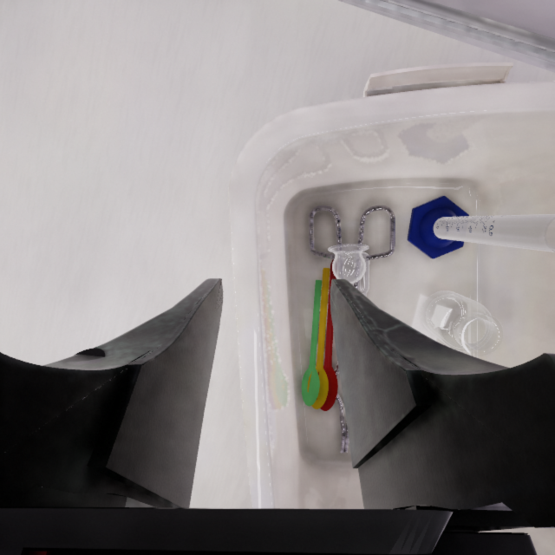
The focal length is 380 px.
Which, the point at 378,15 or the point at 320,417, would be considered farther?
the point at 320,417

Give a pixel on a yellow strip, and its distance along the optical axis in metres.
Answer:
(325, 277), 0.366 metres

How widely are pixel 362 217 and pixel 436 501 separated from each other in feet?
0.983

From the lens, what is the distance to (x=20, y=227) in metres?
0.373

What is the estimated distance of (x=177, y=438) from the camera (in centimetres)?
9.4

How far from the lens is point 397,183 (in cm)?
35.1

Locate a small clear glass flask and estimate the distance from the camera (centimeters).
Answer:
(455, 315), 31.2 centimeters

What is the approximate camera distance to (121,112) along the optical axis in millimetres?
355

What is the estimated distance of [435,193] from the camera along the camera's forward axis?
1.161 feet

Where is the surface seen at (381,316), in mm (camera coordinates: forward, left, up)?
(104, -28, -10)

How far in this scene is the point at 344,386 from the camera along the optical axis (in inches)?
5.04

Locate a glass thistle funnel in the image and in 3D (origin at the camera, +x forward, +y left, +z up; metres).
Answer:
[353,266], at (0.325, -0.065, 0.009)

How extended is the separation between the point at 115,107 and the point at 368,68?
0.768 feet

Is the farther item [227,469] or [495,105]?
[227,469]

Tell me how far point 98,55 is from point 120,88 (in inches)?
1.37

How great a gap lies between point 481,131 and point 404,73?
5.3 cm

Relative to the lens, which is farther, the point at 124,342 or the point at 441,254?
the point at 441,254

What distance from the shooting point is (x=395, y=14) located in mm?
356

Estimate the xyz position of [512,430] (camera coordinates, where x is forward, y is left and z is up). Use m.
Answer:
(0.040, -0.024, -0.016)

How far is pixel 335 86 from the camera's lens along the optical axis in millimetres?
346

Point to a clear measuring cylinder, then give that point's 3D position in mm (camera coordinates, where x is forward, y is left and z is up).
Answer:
(448,221), at (313, -140, 46)
